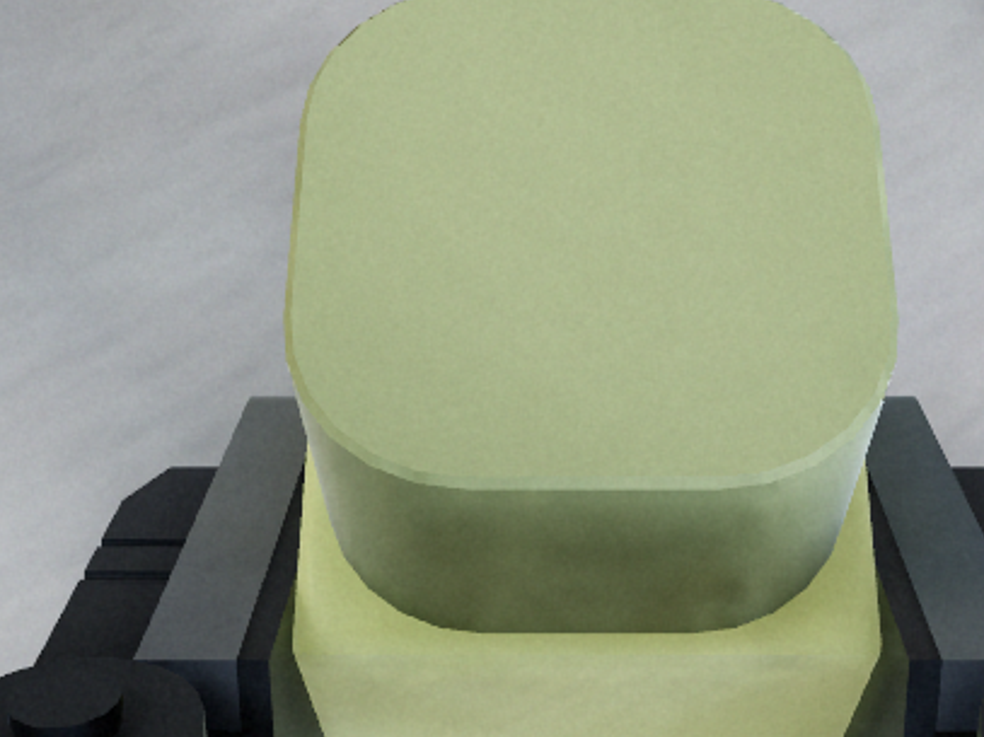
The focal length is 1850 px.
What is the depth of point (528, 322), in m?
0.084
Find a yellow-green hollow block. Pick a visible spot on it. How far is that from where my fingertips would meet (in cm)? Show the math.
Where the fingertips would meet: at (583, 567), depth ≈ 12.2 cm
Yellow-green hollow block: at (525, 216), depth ≈ 8.6 cm
Ahead = object depth − fingertip depth = 8.6 − 12.2 = -3.6 cm
Right of the fingertips ≈ -0.3 cm
Down from the fingertips ≈ -2.0 cm
Total distance = √(ahead² + right² + down²) = √((-3.6)² + (-0.3)² + (-2.0)²) = 4.1 cm
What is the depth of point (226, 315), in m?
0.163
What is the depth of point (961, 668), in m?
0.090
